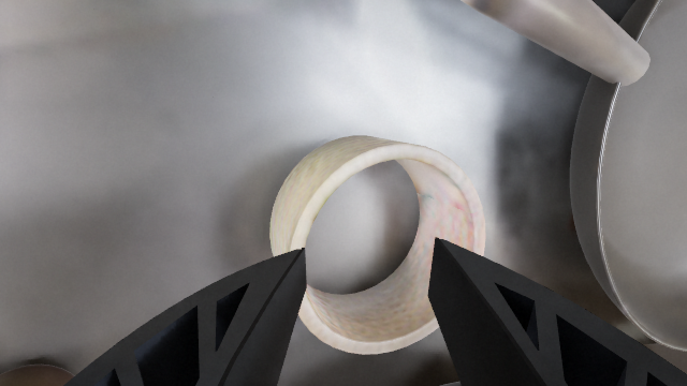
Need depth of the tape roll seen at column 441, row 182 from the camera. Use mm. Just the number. 188
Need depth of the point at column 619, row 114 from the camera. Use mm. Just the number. 247
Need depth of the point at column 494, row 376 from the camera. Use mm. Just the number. 62
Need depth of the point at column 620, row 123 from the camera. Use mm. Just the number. 249
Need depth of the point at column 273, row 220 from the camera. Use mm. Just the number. 194
